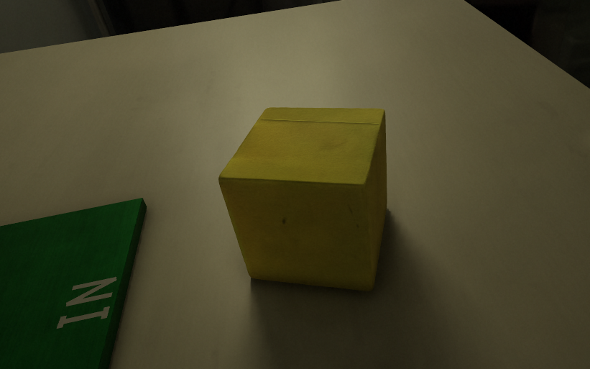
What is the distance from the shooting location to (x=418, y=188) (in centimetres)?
24.6

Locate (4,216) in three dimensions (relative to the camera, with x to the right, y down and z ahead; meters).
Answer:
(-0.182, 0.020, 0.289)

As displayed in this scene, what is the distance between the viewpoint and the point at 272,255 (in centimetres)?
19.8

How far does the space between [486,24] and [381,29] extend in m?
0.10

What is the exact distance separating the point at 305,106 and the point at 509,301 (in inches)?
8.51

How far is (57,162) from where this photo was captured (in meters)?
0.34

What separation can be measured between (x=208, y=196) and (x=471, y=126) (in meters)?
0.18

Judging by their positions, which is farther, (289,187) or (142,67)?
(142,67)

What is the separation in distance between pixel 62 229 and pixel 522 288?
23.8cm

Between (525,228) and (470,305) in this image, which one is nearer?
(470,305)

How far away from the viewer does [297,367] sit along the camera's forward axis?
17.3cm

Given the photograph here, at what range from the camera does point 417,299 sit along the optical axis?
0.19 metres

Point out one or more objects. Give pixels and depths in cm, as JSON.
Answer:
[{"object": "yellow cube", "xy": [279, 193], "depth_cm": 17.3}]

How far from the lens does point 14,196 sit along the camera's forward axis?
30.7 centimetres

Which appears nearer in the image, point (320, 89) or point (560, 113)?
point (560, 113)

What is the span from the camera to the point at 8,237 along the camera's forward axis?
25.7 cm

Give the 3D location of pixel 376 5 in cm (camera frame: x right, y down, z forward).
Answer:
(9.9, -21.8, 52.7)

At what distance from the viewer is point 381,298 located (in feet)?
0.63
